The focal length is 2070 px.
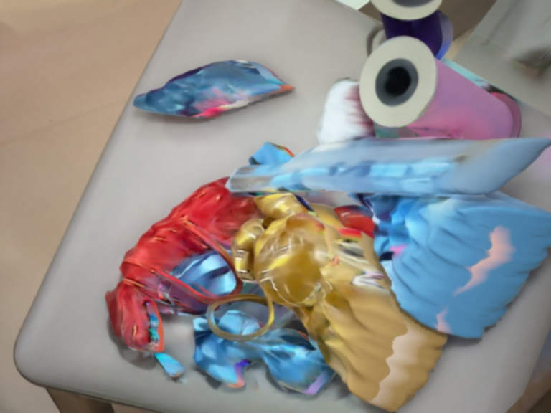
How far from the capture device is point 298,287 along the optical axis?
1660 millimetres

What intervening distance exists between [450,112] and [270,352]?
24.4cm

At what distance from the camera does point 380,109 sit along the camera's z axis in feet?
5.50

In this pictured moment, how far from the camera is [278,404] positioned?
5.610 feet

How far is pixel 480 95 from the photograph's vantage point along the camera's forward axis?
171.6 cm

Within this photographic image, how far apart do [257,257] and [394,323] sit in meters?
0.12

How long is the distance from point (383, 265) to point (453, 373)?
11.3 cm

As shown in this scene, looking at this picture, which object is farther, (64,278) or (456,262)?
(64,278)

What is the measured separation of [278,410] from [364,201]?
0.614 ft

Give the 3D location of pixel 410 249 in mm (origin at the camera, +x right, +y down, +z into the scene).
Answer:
(108, 35, 1656)

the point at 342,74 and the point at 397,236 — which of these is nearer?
the point at 397,236

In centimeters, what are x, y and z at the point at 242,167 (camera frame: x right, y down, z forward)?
(-2.8, -3.3, 172.2)

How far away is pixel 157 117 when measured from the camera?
1.81 meters

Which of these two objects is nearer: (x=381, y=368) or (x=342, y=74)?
(x=381, y=368)

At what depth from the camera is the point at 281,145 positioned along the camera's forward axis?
1.74 meters

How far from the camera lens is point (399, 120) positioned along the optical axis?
1664 millimetres

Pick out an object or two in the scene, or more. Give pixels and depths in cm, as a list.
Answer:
- translucent blue packaging [396,171]: 166.2 cm
- pink ribbon spool [435,97]: 166.2 cm

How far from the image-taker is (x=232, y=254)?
169.4 centimetres
